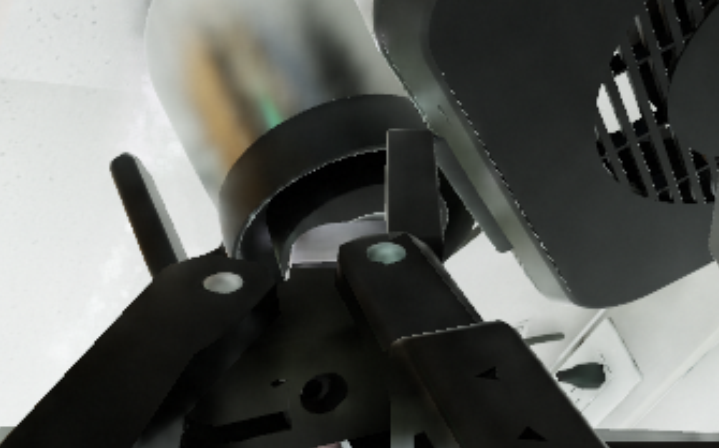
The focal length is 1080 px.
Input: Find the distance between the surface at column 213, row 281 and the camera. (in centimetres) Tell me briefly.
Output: Somewhere near 11.8 centimetres.
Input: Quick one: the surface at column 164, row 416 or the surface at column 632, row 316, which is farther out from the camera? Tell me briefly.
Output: I think the surface at column 632, row 316.
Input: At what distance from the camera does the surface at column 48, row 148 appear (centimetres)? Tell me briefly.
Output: The camera is 67.2 centimetres from the surface at column 48, row 148.
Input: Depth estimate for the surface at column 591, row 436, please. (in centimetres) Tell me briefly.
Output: 8.9 centimetres, roughly.
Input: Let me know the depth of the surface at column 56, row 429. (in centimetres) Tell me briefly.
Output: Close to 9.7 centimetres.
